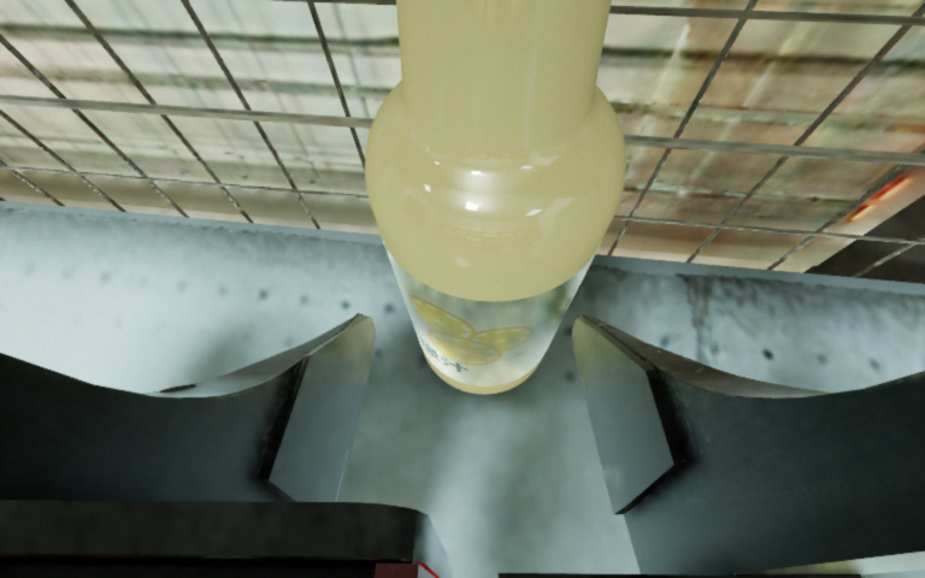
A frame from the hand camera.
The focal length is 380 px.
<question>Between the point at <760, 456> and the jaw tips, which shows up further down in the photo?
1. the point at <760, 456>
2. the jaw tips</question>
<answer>1</answer>
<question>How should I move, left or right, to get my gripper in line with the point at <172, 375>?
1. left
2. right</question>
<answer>1</answer>
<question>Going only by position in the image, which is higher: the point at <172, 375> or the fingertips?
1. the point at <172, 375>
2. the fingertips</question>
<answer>2</answer>
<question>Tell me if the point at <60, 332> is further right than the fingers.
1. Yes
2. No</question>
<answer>2</answer>
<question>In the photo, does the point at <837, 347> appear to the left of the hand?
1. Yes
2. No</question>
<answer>2</answer>
